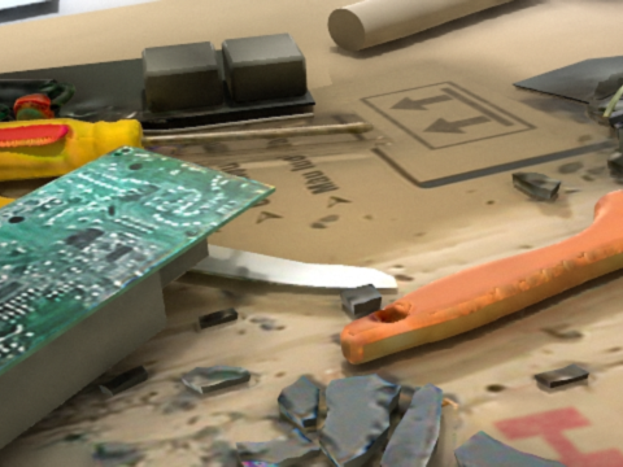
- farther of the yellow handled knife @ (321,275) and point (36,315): yellow handled knife @ (321,275)
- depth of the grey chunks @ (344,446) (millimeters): 229
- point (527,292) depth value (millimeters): 285
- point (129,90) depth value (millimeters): 485
